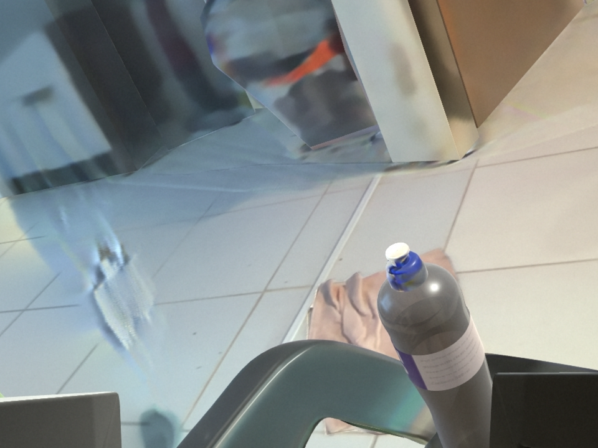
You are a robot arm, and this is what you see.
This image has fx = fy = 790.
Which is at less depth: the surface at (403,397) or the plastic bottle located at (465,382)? the plastic bottle located at (465,382)
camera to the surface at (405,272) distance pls 506 mm
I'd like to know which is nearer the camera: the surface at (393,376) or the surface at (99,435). the surface at (99,435)
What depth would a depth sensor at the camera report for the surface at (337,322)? 1545 mm
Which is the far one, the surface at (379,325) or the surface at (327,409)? the surface at (379,325)
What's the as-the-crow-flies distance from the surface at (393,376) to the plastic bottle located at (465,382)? 137 mm
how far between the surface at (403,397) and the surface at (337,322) 876 mm
